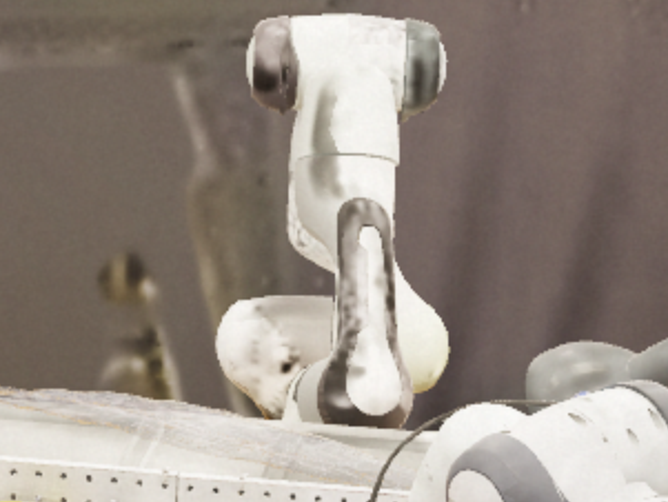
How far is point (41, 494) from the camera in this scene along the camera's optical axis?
4.432 m

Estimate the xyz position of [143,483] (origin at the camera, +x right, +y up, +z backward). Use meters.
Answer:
(-0.187, -0.227, -4.412)

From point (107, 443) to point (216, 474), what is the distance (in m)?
0.141

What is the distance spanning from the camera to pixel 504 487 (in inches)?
134.43

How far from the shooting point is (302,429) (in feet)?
15.037

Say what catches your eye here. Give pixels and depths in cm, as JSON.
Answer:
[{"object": "translucent plastic sheet", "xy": [302, 456], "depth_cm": 445.7}]

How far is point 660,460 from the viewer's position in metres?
3.487

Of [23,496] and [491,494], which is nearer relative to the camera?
[491,494]

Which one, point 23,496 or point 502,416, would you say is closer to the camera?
point 502,416

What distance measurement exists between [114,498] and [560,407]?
1018 millimetres

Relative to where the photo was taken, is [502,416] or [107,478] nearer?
[502,416]

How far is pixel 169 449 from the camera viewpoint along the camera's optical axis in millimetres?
4546

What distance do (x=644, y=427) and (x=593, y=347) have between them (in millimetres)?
1102

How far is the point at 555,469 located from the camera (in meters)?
3.430

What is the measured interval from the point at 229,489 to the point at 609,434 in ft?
3.244

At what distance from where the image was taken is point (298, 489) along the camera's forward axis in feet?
14.394

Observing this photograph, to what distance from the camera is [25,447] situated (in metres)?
4.537

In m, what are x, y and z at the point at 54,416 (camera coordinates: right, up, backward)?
(-0.287, -0.170, -4.611)
